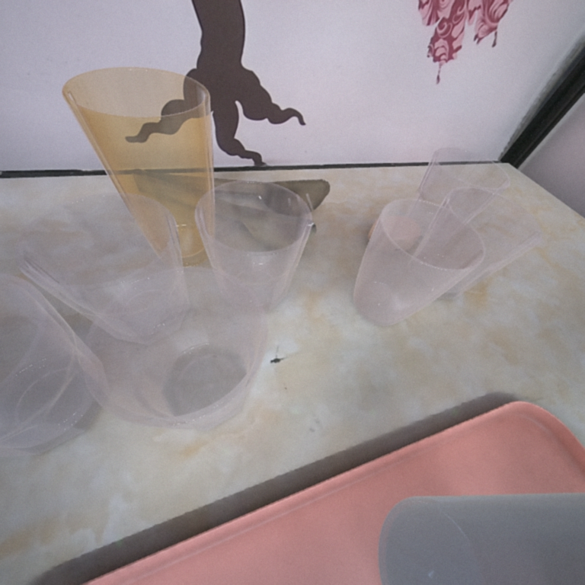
How much distance separates the camera from the surface at 83,445? Answer: The depth is 166 mm.
What distance is the surface at 361,500 from the camera at? Answer: About 166 mm from the camera.
Distance between the surface at 83,445 and the surface at 550,183 please Answer: Approximately 815 mm.
Roughly how far is the frosted clear glass located at 391,286 from the surface at 361,500 in the actual scene? Answer: approx 146 mm
